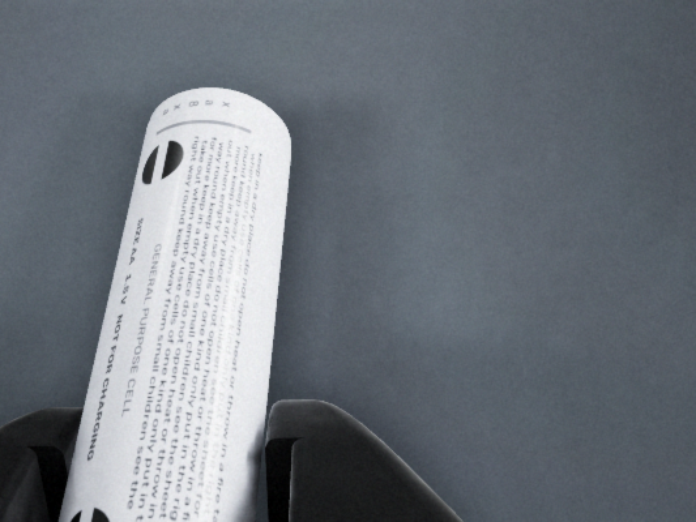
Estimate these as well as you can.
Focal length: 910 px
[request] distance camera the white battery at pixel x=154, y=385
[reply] The image puts the white battery at pixel x=154, y=385 at a depth of 66 millimeters.
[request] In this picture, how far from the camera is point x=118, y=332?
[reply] Point x=118, y=332 sits 70 millimeters from the camera.
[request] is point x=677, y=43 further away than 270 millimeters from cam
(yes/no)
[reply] No.
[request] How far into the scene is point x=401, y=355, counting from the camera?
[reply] Looking through the camera, point x=401, y=355 is about 96 millimeters away.
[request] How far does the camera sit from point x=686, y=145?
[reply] From the viewpoint of this photo, point x=686, y=145 is 107 millimeters away.
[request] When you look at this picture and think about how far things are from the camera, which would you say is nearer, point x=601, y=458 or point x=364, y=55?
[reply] For point x=601, y=458 versus point x=364, y=55, closer to the camera is point x=601, y=458.
